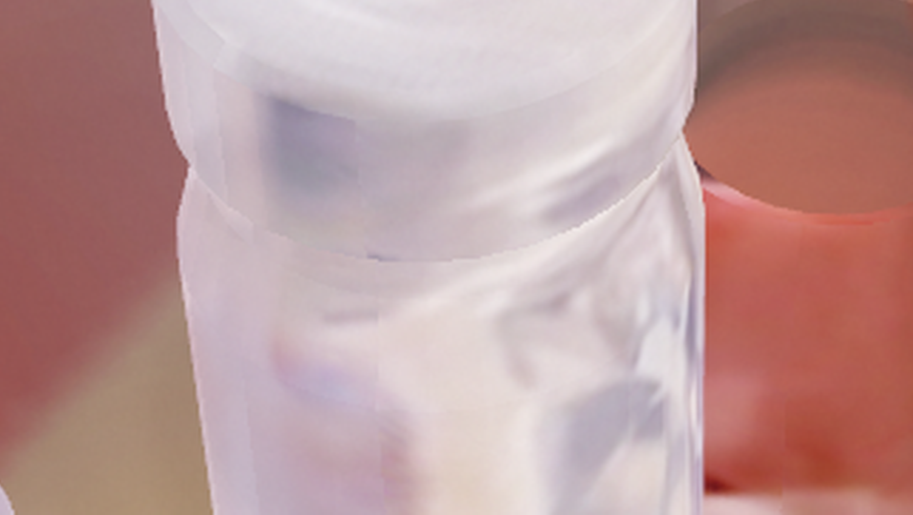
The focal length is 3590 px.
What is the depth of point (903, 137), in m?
0.725
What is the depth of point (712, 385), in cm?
65.8
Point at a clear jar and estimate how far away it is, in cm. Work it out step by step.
Pixel: (445, 359)
Edges: (185, 311), (704, 269)
Size in pixels = sqrt((704 - 185)**2 + (311 - 269)**2) = 521 px
True size ~ 8.3 cm
Distance = focal length * true size / size in pixels = 3590 * 8.3 / 521 = 57.2 cm
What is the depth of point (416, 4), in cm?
52.7
